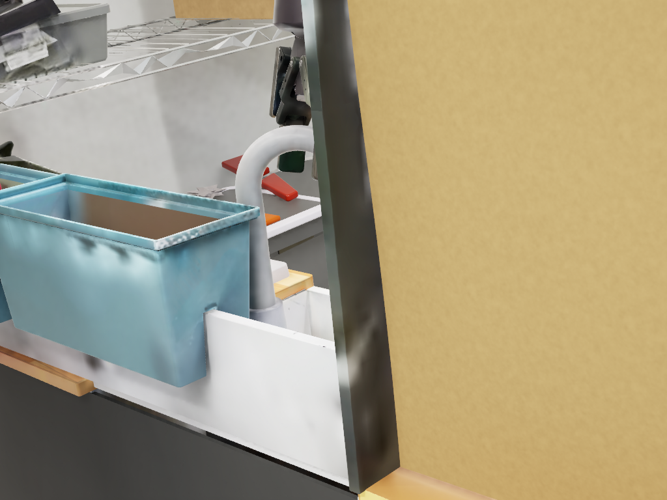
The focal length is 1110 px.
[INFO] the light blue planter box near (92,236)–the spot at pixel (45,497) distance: 41 centimetres
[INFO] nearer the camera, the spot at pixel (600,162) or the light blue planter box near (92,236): the spot at pixel (600,162)
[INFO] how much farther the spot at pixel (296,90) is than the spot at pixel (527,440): 20 centimetres
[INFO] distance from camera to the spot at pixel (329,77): 67 centimetres
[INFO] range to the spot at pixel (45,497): 112 centimetres
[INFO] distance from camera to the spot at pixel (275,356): 78 centimetres
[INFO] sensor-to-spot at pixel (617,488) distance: 65 centimetres
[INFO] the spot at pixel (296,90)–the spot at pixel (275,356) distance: 23 centimetres
